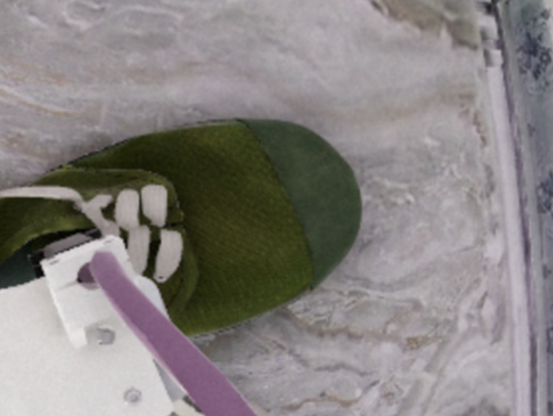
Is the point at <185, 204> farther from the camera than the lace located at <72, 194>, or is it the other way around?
The point at <185, 204>
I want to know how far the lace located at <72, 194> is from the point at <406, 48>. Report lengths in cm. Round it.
22 centimetres
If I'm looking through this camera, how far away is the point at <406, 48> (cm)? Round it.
33 centimetres
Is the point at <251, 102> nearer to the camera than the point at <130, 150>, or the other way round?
The point at <130, 150>
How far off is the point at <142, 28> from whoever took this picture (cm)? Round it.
29 centimetres
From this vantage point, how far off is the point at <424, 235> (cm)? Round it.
32 centimetres
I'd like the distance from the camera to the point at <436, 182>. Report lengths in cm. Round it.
32 centimetres
